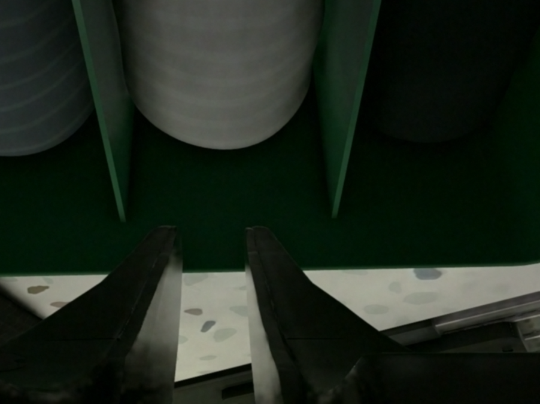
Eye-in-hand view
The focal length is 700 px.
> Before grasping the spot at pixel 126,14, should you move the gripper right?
No.
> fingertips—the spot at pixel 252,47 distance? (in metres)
0.047 m.
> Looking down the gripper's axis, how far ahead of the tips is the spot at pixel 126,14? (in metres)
0.055 m.
